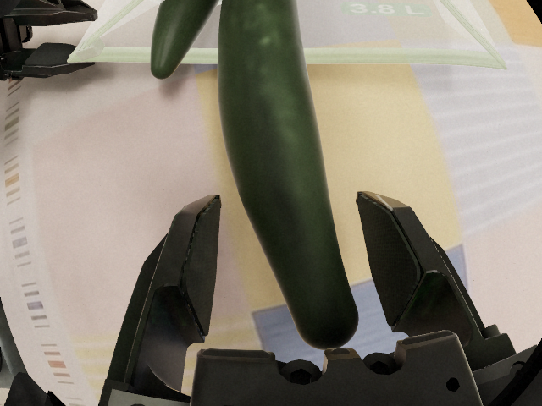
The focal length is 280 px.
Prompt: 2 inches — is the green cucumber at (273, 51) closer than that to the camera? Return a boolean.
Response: false

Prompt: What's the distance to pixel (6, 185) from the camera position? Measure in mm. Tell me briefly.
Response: Pixel (6, 185) is at a depth of 153 millimeters.

